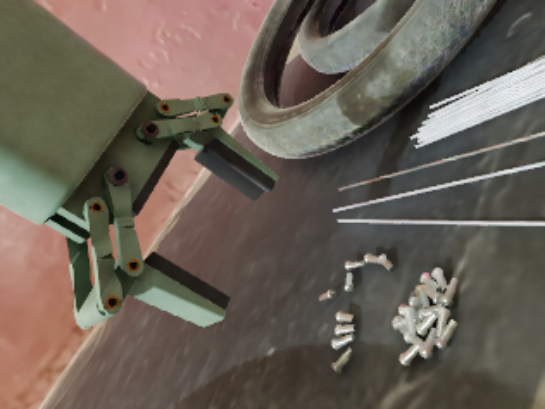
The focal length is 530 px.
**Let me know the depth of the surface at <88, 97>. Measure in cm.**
28.3 centimetres

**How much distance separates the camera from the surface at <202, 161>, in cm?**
34.6 centimetres

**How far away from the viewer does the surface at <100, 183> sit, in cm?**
28.2 centimetres

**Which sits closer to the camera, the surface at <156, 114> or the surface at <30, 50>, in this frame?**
the surface at <30, 50>

